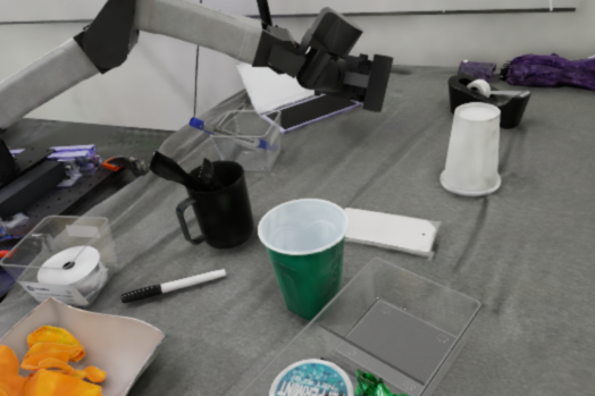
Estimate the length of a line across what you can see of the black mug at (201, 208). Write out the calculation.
Actual size ~ 10.0 cm
Edges: (176, 214), (249, 199)
Size in pixels = sqrt((249 - 176)**2 + (214 - 199)**2) = 75 px
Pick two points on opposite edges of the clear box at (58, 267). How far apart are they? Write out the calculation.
Actual size ~ 13.5 cm
Edges: (31, 295), (107, 219)
Size in pixels = sqrt((107 - 31)**2 + (295 - 219)**2) = 107 px
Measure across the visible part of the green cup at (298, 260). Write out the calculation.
Actual size ~ 8.7 cm
Edges: (273, 271), (344, 243)
Size in pixels = sqrt((344 - 273)**2 + (271 - 243)**2) = 76 px
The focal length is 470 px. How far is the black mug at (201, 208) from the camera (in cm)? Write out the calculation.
Distance = focal length * actual size / size in pixels = 470 * 10.0 / 75 = 62.7 cm
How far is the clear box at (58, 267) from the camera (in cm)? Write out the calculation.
Distance = focal length * actual size / size in pixels = 470 * 13.5 / 107 = 59.3 cm
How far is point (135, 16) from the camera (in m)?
0.668
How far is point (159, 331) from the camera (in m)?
0.487
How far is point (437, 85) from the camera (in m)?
1.042
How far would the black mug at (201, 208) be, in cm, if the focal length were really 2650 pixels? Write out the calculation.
Distance = focal length * actual size / size in pixels = 2650 * 10.0 / 75 = 353.3 cm
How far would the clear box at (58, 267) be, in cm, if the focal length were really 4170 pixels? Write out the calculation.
Distance = focal length * actual size / size in pixels = 4170 * 13.5 / 107 = 526.1 cm
